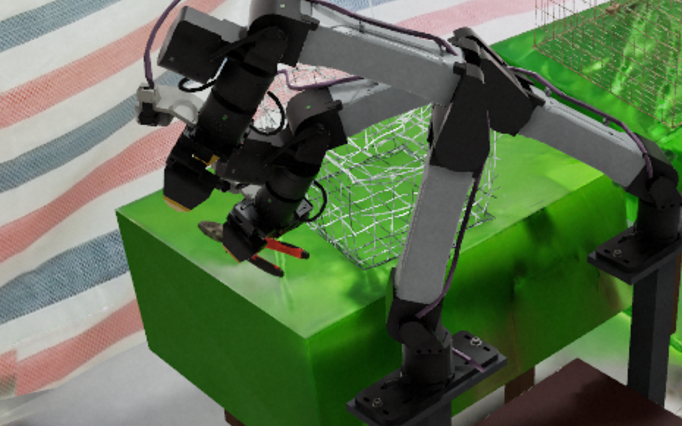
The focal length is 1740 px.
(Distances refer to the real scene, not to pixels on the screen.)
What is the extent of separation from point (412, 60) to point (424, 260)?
0.884 ft

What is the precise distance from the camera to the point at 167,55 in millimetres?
1929

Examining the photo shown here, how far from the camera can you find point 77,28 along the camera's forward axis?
269.8 centimetres

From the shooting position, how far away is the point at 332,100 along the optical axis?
7.292 ft

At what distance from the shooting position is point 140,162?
292.2 centimetres

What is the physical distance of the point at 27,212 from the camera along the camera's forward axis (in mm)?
2743

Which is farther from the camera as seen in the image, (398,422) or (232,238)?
(232,238)

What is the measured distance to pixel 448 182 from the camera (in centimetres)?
201.7

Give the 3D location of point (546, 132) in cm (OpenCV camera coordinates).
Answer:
(27.2, -10.6, 230.0)

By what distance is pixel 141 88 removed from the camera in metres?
1.986

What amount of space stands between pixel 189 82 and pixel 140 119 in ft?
3.289

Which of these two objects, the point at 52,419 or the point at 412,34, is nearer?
the point at 412,34

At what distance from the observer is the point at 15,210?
2.722 metres

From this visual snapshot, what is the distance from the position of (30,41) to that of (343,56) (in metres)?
0.854

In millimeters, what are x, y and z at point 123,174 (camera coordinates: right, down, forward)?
(-360, -65, 2900)

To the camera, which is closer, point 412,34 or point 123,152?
point 412,34

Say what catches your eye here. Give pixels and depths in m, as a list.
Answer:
- wire cage (609, 11): 2.963 m

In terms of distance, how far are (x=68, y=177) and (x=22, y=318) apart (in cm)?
23.6
